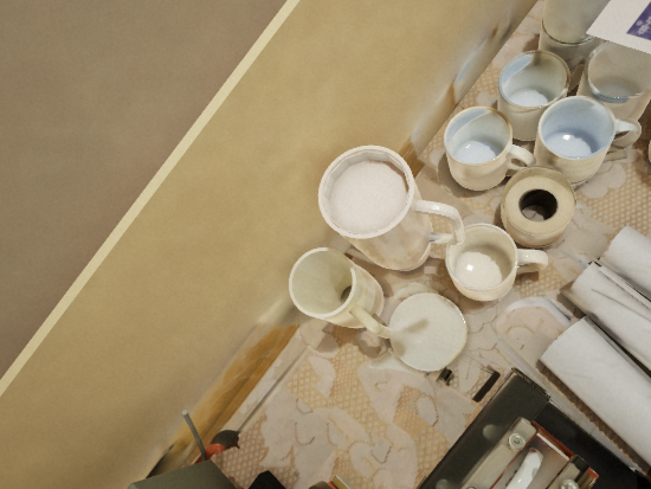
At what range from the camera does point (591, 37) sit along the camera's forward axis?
23.78 inches

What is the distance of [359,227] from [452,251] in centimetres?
17.7

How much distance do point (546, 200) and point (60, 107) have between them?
56.2cm

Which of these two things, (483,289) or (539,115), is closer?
(483,289)

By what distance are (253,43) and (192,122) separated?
77 millimetres

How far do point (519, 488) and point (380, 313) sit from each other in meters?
0.285

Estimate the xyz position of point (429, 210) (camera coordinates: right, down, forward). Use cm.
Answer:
(10.3, -3.4, 48.9)

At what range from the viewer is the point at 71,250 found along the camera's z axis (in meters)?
0.355

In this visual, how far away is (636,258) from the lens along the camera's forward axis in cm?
56.6

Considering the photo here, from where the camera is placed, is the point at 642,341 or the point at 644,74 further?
the point at 644,74

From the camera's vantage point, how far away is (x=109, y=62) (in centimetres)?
29.4

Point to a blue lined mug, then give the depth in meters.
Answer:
(484, 143), 0.701 meters

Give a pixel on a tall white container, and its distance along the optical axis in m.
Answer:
[356,188], 0.517 m

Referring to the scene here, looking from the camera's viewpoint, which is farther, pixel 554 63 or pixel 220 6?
pixel 554 63

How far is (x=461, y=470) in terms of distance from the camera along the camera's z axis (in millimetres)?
489

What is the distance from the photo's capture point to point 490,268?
2.160 ft

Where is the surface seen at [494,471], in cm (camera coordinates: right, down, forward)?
(16.3, 21.9, 47.8)

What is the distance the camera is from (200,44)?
33.7 cm

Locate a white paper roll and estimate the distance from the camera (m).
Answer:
[577, 348], 0.559 m

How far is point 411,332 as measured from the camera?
67.3cm
